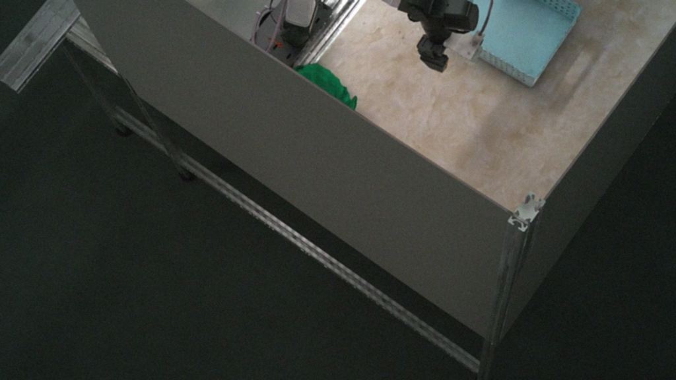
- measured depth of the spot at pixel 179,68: 2.65m
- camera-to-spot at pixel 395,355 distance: 3.73m
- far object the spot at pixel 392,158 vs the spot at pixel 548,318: the spot at pixel 548,318
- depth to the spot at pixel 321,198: 2.84m
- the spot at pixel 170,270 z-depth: 3.84m
